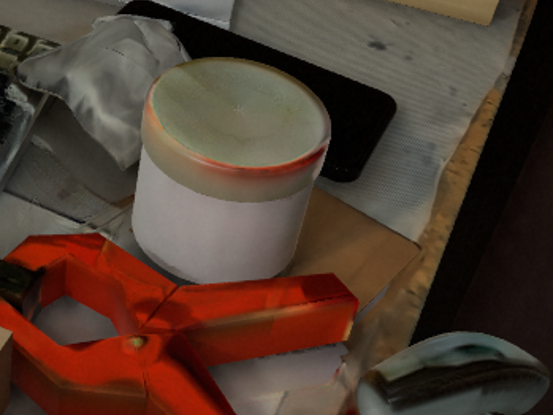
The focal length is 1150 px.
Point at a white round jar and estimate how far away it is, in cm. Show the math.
Position in the image: (224, 238)
Edge pixels: (133, 206), (297, 242)
Apparent size = sqrt((297 - 133)**2 + (242 - 206)**2) = 168 px
True size ~ 7.0 cm
Depth = focal length * true size / apparent size = 1150 * 7.0 / 168 = 47.9 cm
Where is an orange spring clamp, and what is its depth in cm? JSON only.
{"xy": [144, 390], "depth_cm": 40.2}
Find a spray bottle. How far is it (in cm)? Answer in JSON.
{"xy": [488, 374], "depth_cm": 40.8}
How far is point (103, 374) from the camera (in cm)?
40.4
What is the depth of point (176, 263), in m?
0.47
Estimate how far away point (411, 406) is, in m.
0.39
